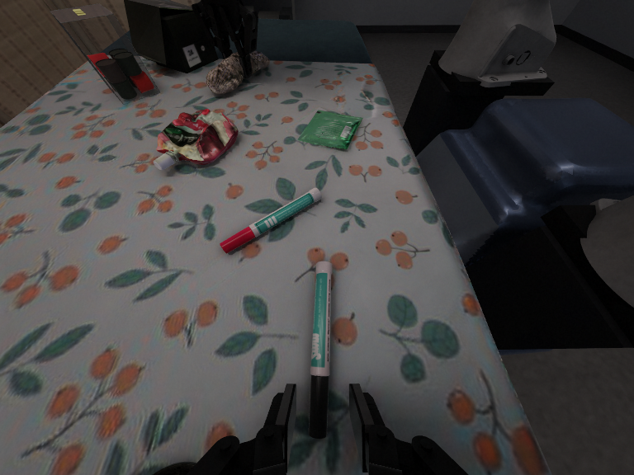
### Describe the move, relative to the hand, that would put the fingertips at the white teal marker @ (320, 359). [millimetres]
left 1 mm; up 12 mm; forward 33 mm

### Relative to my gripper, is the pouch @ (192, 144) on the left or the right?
left

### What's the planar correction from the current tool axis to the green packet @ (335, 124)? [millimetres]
right 29 mm; up 334 mm

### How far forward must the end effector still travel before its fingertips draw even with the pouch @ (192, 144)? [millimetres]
133 mm

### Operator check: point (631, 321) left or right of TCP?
right

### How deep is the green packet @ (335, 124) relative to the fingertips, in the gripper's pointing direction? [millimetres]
182 mm

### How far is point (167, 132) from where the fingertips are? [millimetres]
394 mm

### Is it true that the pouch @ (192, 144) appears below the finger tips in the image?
no

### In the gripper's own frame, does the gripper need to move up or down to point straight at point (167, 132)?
up

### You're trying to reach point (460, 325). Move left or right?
right

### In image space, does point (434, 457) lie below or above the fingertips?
below

